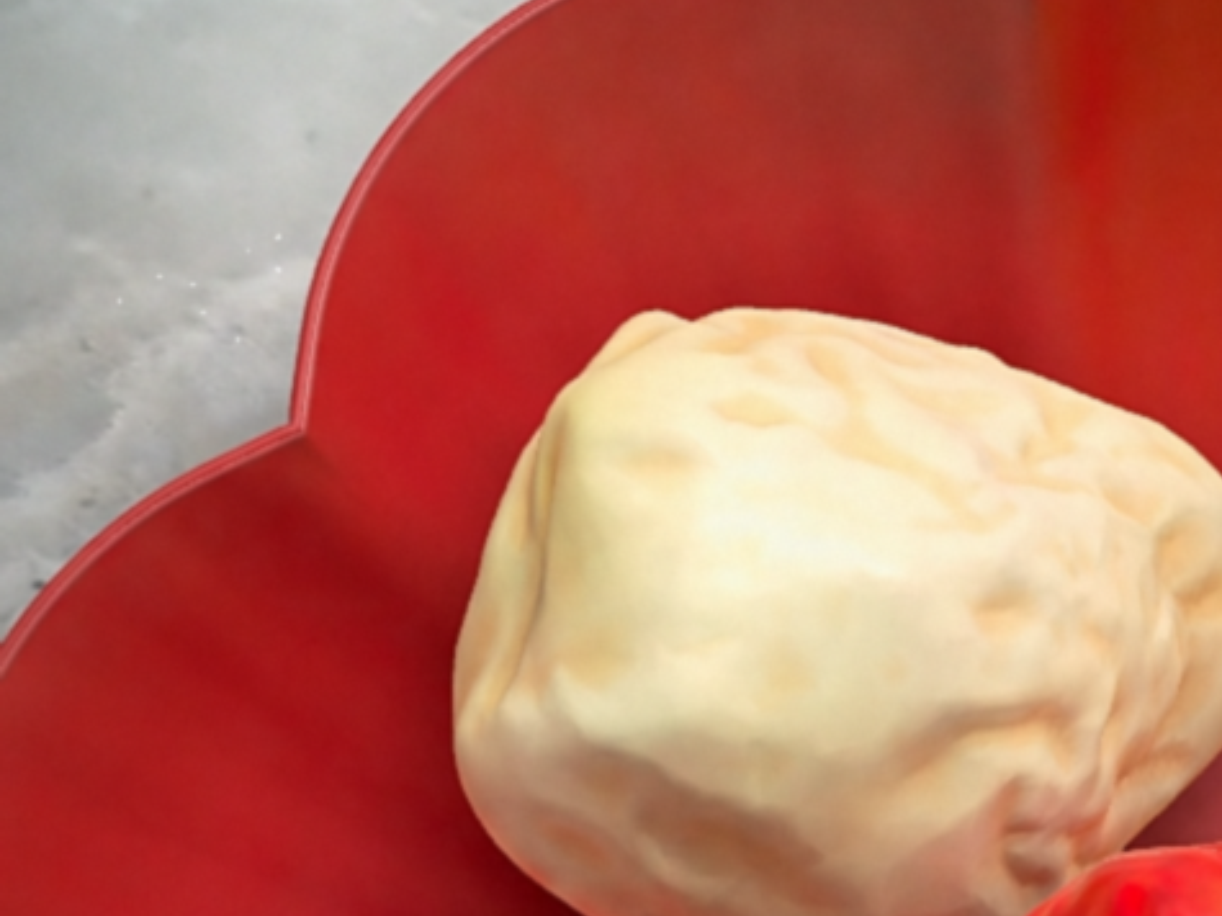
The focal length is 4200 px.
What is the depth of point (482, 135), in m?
0.417
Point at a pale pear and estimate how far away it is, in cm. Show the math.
Location: (991, 688)
Edge pixels: (535, 434), (1124, 845)
Span in the image = √((1124 − 535)² + (845 − 434)²) = 718 px
Real span ≈ 7.1 cm
Distance from the camera = focal length × real span ÷ span in the image = 4200 × 7.1 ÷ 718 = 41.5 cm
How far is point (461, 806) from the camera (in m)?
0.434
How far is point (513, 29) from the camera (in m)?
0.415
